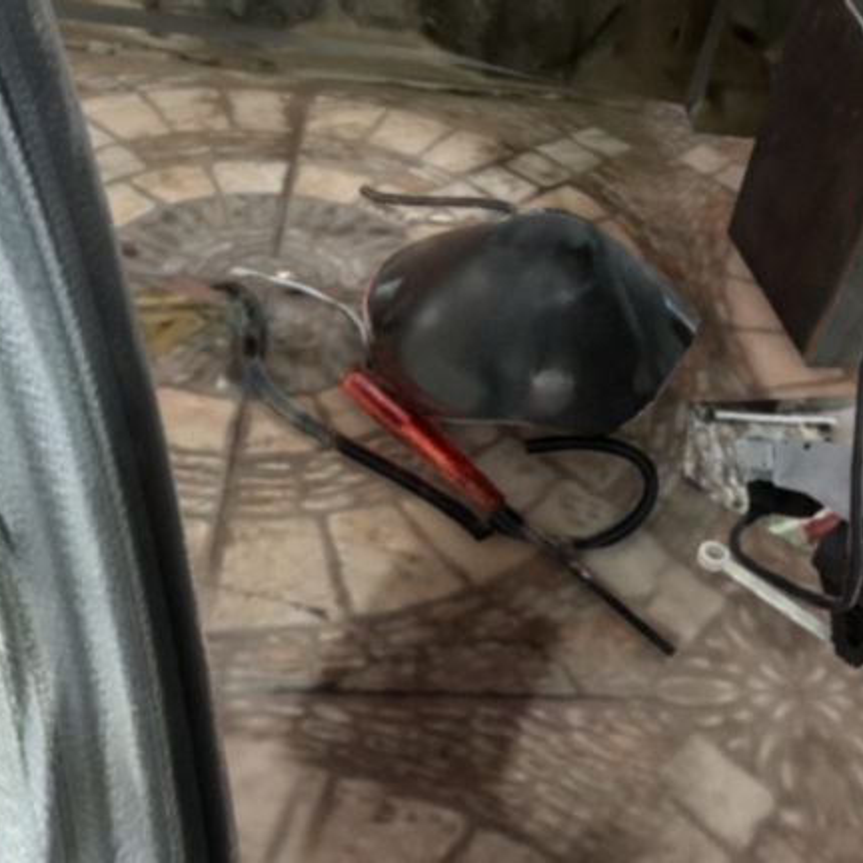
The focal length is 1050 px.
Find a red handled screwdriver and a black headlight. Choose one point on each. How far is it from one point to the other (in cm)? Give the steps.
Red handled screwdriver: at (406, 420), depth: about 73.2 cm
Black headlight: at (526, 276), depth: about 69.2 cm
Difference across the image: about 12.7 cm
Depth difference = 73.2 - 69.2 = 4.0 cm
Distance = sqrt(difference across the image^2 + depth difference^2) = sqrt(12.7^2 + 4.0^2) = 13.3 cm
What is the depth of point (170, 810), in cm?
36.1
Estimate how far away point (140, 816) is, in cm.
34.9
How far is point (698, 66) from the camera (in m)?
1.21
